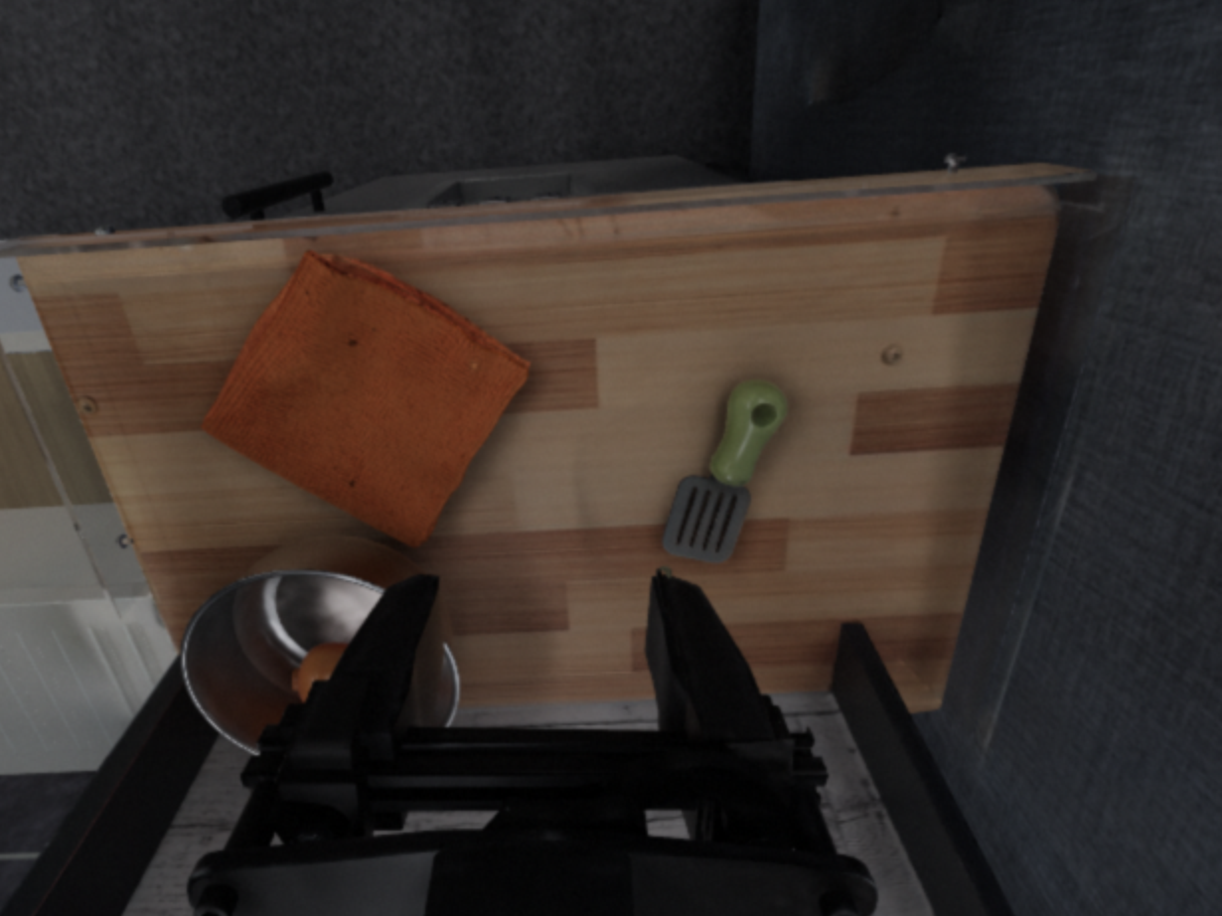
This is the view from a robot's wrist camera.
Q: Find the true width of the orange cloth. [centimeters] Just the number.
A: 10.2
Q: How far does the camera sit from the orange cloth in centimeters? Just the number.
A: 28.1
